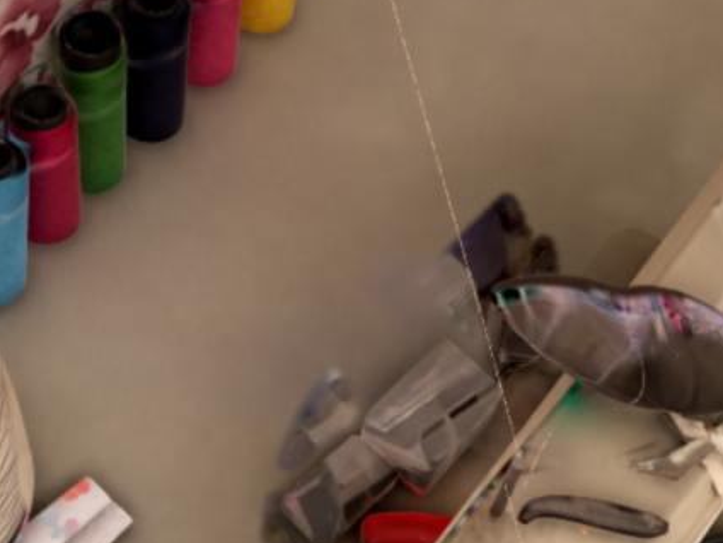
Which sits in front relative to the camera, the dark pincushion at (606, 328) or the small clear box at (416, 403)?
dark pincushion
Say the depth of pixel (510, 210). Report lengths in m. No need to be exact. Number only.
1.04
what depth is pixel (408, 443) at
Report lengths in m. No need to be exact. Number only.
0.92
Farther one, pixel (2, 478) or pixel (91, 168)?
pixel (91, 168)
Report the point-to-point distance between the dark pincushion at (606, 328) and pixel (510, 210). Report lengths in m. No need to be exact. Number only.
0.34
